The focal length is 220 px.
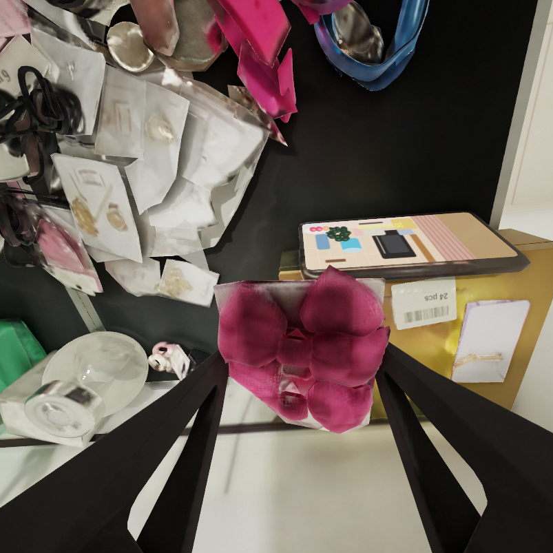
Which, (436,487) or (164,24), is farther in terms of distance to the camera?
(164,24)

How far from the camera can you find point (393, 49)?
13.5 cm

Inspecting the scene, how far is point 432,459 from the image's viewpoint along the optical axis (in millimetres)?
77

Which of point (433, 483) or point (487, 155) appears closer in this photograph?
point (433, 483)

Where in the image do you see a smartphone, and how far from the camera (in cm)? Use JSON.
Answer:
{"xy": [427, 234], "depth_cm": 17.2}

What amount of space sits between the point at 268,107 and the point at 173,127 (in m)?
0.07

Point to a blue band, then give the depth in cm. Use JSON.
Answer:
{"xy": [414, 3], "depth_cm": 10.3}

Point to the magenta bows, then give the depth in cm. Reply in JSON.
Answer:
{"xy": [319, 366], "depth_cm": 9.8}

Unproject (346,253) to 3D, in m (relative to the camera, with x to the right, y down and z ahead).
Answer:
(0.057, -0.021, 0.170)

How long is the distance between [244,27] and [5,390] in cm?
39.7

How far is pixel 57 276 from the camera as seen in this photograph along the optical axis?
0.816ft

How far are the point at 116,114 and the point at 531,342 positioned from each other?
388mm

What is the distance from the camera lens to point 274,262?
0.23 metres

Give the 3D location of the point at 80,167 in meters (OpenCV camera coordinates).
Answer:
(-0.145, -0.084, 0.171)

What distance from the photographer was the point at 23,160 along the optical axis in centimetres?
17.7

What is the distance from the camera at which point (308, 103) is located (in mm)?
164

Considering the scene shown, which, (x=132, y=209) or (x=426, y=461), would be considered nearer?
(x=426, y=461)

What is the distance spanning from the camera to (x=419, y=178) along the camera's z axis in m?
0.18

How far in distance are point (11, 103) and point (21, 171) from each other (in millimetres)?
46

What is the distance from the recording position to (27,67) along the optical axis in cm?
14.7
